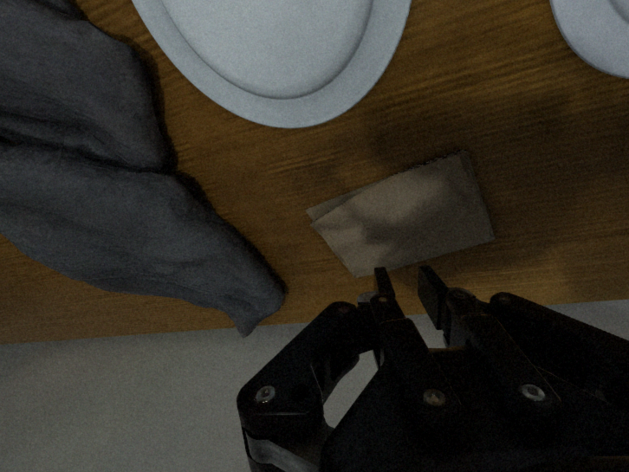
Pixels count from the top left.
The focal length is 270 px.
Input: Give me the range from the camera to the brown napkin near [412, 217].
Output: About 0.247 metres.
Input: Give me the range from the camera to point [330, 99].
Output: About 0.203 metres.
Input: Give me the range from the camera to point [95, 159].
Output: About 0.269 metres.
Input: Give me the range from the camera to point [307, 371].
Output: About 0.084 metres.
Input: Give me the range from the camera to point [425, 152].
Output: About 0.210 metres.
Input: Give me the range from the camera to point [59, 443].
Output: About 0.482 metres.
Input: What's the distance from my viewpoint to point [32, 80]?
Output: About 0.210 metres.
